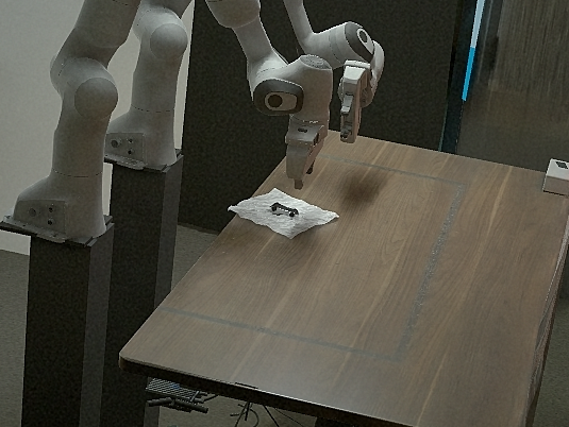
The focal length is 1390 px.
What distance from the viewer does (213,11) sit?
115.70 inches

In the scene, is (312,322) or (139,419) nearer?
(312,322)

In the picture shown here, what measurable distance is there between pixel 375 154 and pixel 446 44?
1.191 meters

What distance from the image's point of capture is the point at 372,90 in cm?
337.9

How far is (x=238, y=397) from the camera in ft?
8.187

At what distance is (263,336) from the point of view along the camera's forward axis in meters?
2.676

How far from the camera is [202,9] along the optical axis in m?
4.953

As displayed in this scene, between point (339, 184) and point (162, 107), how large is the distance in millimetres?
483

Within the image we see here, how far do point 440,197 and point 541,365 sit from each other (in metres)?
0.881

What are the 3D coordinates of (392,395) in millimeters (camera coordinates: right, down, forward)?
(197, 331, 2520)

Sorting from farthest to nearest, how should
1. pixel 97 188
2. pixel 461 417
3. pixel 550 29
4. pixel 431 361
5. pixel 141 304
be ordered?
pixel 550 29 > pixel 141 304 > pixel 97 188 > pixel 431 361 > pixel 461 417

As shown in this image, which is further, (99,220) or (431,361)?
(99,220)

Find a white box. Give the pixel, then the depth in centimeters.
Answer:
[561,182], 358.2 centimeters

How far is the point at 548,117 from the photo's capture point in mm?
4862

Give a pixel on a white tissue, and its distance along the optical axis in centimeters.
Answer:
(290, 225), 319.3 centimeters

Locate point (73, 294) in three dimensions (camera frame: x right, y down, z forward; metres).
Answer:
(-0.459, 0.178, 3.026)

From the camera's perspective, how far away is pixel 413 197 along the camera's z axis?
3.462 metres

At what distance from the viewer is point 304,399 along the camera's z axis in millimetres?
2469

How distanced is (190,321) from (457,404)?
0.545m
